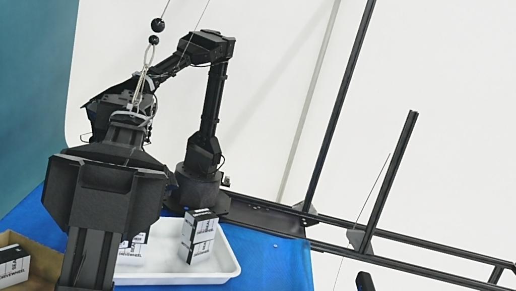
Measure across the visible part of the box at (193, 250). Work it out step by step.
True span: about 7.4 cm
Opposite edges: (178, 248), (210, 253)
Span in pixels = sqrt((210 - 178)^2 + (253 - 248)^2) = 32 px
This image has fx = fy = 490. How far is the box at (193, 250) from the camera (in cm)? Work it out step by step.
Distance from the camera = focal length * true span / span in pixels = 490 * 7.4 / 32 = 113.3 cm
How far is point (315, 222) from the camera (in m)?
1.43
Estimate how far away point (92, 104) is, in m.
0.82
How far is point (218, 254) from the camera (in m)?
1.12
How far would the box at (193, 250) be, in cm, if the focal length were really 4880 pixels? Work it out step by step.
Distance from the camera = focal length * true span / span in pixels = 4880 * 7.4 / 32 = 1128.5 cm
